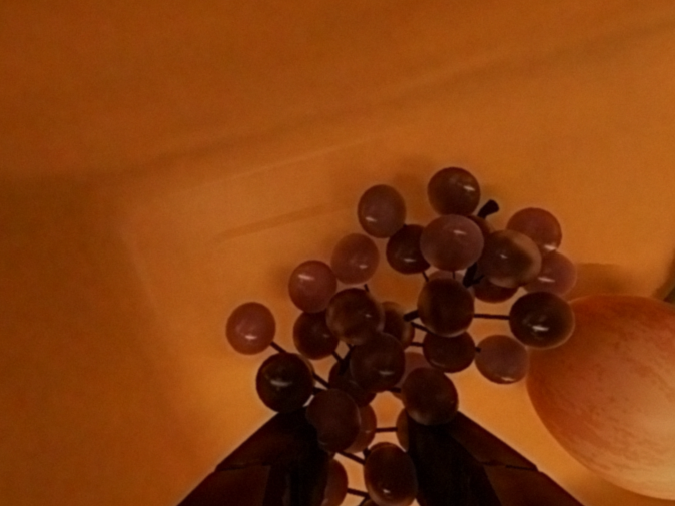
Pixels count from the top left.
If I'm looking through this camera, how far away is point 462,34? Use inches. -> 2.7 inches
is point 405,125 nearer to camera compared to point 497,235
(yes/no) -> no
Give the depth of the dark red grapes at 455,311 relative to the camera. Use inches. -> 3.2 inches
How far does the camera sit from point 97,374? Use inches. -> 4.4 inches
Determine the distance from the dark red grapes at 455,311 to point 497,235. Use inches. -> 1.0 inches
